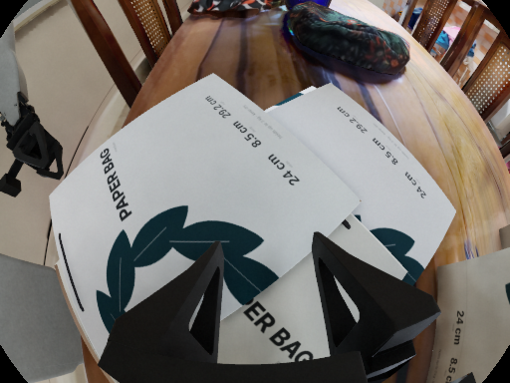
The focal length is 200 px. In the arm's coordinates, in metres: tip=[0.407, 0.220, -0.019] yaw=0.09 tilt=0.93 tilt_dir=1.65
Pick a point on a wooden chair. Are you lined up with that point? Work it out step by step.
Wooden chair: at (111, 45)
Where the gripper would land if lowered vertically: (266, 253)
Error right in the picture ≈ -0.264 m
Error up in the picture ≈ 0.349 m
Picture right, in the arm's axes = (cos(yaw), sin(yaw)) = (cos(0.09), sin(0.09)) = (0.996, 0.090)
Picture up, in the arm's axes = (-sin(yaw), cos(yaw)) = (-0.090, 0.996)
Move = error right × picture right + error up × picture up = -0.264 × (0.996, 0.090) + 0.349 × (-0.090, 0.996) = (-0.294, 0.324) m
Goal = tip + move = (0.407, 0.220) + (-0.294, 0.324) = (0.113, 0.544) m
Distance to move = √((-0.294)² + 0.324²) = 0.438 m
Lined up (within 0.02 m)? 0.438 ≥ 0.02, so no
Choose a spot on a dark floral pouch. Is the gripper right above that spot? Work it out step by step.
Dark floral pouch: at (316, 18)
Where the gripper would land if lowered vertically: (266, 253)
Error right in the picture ≈ 0.117 m
Error up in the picture ≈ 0.356 m
Picture right, in the arm's axes = (cos(yaw), sin(yaw)) = (cos(0.09), sin(0.09)) = (0.996, 0.090)
Picture up, in the arm's axes = (-sin(yaw), cos(yaw)) = (-0.090, 0.996)
Move = error right × picture right + error up × picture up = 0.117 × (0.996, 0.090) + 0.356 × (-0.090, 0.996) = (0.084, 0.365) m
Goal = tip + move = (0.407, 0.220) + (0.084, 0.365) = (0.491, 0.585) m
Distance to move = √(0.084² + 0.365²) = 0.375 m
Lined up (within 0.02 m)? 0.375 ≥ 0.02, so no
